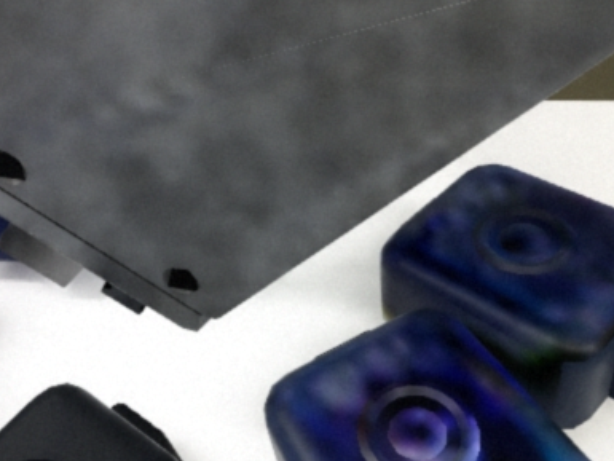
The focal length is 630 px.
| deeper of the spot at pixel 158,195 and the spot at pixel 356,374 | The spot at pixel 356,374 |
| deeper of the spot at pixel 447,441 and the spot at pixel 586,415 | The spot at pixel 586,415 |
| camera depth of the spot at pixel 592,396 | 12.9 cm |
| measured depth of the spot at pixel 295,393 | 12.2 cm |
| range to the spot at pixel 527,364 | 12.7 cm |
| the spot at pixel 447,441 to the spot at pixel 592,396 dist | 3.8 cm |
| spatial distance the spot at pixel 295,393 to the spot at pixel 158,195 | 6.3 cm |
